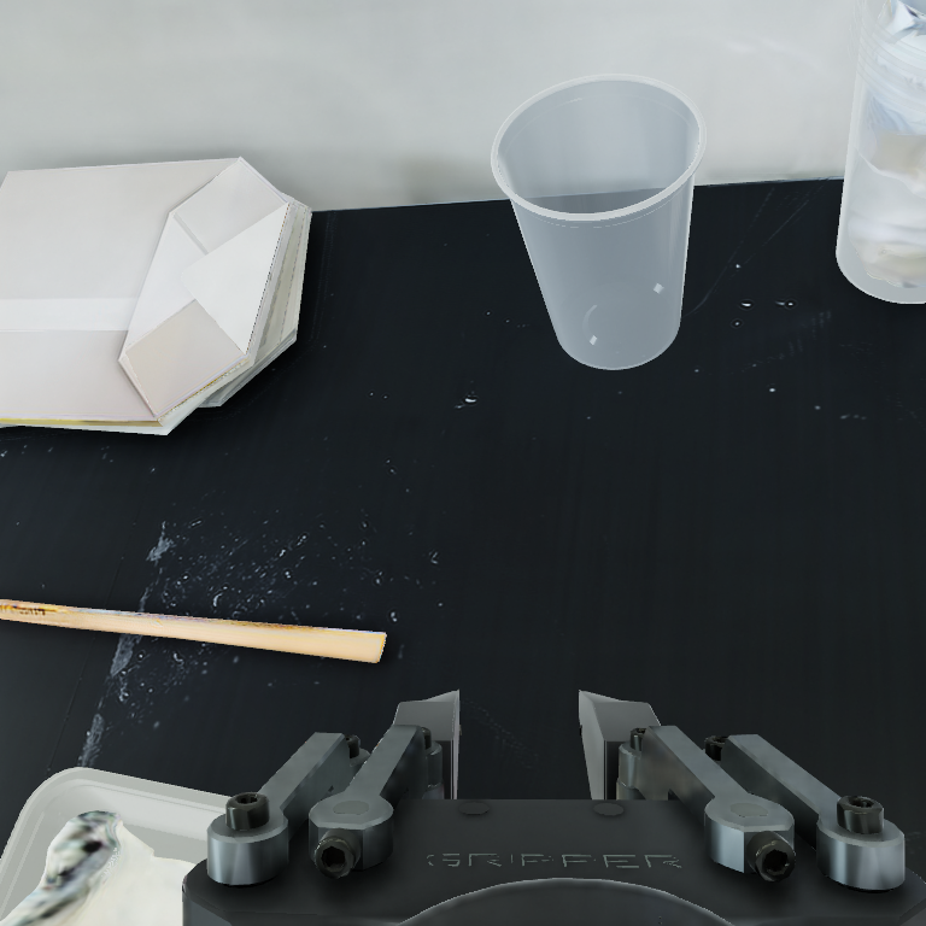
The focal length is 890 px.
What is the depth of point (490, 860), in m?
0.116
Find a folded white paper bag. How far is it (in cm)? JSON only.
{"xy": [164, 269], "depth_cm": 47.9}
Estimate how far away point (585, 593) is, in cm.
36.9
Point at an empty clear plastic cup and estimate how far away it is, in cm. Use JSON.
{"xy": [593, 201], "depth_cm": 41.6}
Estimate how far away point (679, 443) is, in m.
0.398
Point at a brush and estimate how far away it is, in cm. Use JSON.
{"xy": [169, 628], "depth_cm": 39.0}
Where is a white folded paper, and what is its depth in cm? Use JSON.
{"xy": [129, 429], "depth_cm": 44.3}
